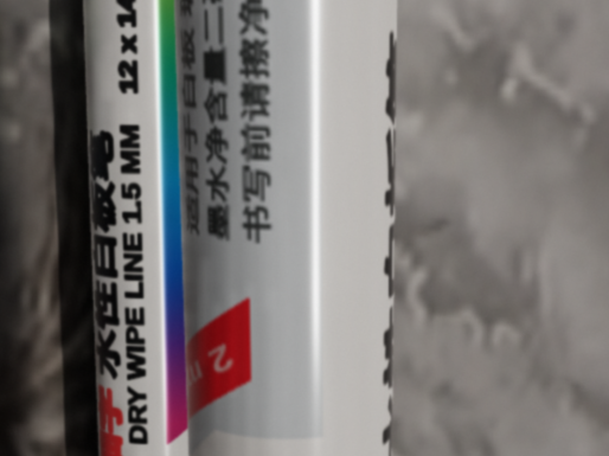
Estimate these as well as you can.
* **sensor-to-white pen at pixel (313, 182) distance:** 5.2 cm
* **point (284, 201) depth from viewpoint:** 5.2 cm
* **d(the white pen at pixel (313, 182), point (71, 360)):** 6.7 cm
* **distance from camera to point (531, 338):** 10.9 cm
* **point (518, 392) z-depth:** 11.0 cm
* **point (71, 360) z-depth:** 11.3 cm
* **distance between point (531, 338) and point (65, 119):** 4.7 cm
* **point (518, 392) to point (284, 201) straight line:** 6.4 cm
